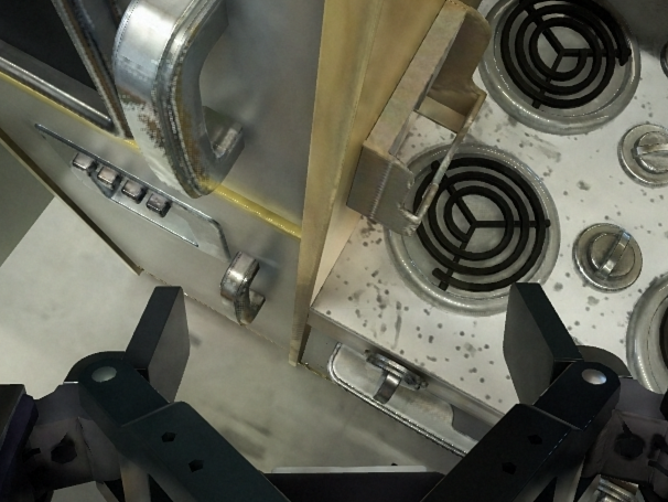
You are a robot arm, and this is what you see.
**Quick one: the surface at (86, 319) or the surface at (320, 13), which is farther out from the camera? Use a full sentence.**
Comparing the surface at (320, 13) with the surface at (86, 319), the object at greater depth is the surface at (86, 319).

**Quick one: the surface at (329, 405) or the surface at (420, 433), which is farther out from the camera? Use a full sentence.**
Comparing the surface at (420, 433) with the surface at (329, 405), the object at greater depth is the surface at (329, 405).

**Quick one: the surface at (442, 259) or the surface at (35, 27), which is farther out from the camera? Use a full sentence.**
Comparing the surface at (35, 27) with the surface at (442, 259), the object at greater depth is the surface at (442, 259).

